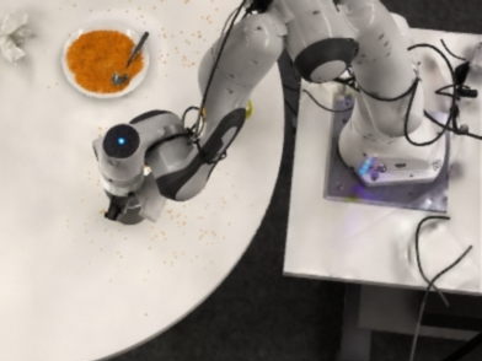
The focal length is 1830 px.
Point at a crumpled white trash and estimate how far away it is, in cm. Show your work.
Location: (10, 41)
Endpoints: (2, 53), (28, 16)
Apparent span = sqrt((28 - 2)^2 + (53 - 16)^2) = 45 px
Actual span: about 9.9 cm
Distance from the camera = focal length * actual span / apparent span = 1830 * 9.9 / 45 = 402.6 cm
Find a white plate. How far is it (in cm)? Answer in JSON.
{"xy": [85, 28], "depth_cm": 406.4}
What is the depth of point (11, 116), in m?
4.018
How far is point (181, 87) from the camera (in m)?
4.029
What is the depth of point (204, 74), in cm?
336.9
